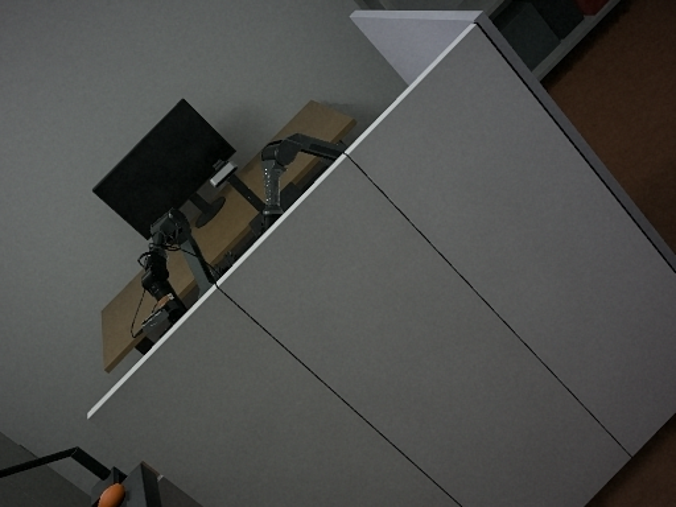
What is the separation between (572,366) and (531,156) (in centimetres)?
55.9

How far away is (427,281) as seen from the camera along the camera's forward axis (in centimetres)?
203.6

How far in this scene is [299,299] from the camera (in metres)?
1.959

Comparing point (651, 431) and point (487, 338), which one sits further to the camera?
point (651, 431)

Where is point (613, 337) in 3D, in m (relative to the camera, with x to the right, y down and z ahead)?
(0.696, 0.212, 2.223)

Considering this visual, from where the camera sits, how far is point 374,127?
1905mm

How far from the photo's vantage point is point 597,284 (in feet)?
7.115

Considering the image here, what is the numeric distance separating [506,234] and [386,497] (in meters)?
0.706

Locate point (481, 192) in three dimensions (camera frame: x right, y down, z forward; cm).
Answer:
(32.8, -14.1, 201.5)

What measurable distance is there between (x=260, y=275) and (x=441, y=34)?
0.786m

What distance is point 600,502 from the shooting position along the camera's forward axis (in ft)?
7.803

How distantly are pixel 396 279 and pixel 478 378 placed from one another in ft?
1.139

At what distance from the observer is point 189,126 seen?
160.31 inches

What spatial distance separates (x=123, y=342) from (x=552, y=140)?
234.8 centimetres

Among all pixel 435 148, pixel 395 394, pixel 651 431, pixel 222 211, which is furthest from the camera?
pixel 222 211

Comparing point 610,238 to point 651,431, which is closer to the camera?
point 610,238

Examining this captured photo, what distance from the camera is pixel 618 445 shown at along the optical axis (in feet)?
7.605

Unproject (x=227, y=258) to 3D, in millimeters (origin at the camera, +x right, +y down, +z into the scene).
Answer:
(-424, 18, 3385)

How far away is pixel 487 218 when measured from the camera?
6.684 ft

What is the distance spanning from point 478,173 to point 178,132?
7.712ft

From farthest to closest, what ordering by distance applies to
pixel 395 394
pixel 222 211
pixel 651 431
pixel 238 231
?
pixel 222 211
pixel 238 231
pixel 651 431
pixel 395 394

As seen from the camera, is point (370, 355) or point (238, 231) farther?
point (238, 231)

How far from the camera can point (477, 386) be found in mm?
2148
